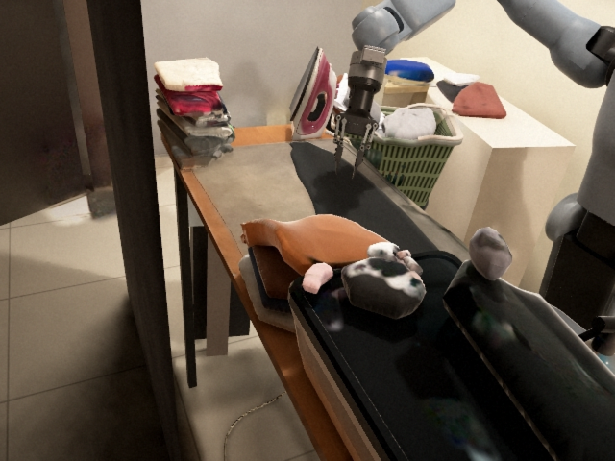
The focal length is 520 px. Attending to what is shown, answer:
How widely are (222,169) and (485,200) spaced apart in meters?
0.970

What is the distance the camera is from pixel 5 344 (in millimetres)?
1913

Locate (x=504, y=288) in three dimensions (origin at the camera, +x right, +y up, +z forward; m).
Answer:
(0.236, -0.070, 0.626)

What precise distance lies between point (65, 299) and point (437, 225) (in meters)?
1.646

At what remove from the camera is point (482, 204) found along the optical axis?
1.771 meters

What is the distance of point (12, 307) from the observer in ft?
6.778

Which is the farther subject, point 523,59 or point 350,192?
point 523,59

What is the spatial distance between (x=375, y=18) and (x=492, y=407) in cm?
77.9

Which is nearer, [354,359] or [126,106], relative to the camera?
[354,359]

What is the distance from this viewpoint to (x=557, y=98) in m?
1.978

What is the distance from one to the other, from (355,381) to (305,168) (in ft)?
2.537

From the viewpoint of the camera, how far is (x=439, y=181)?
1.985 meters

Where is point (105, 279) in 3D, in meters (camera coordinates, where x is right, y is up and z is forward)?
(-0.872, -0.209, 2.253)

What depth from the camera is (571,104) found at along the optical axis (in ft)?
6.333

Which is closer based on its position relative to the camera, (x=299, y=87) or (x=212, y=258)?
(x=299, y=87)

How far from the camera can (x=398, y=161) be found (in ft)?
5.144

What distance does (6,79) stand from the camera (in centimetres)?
224.4
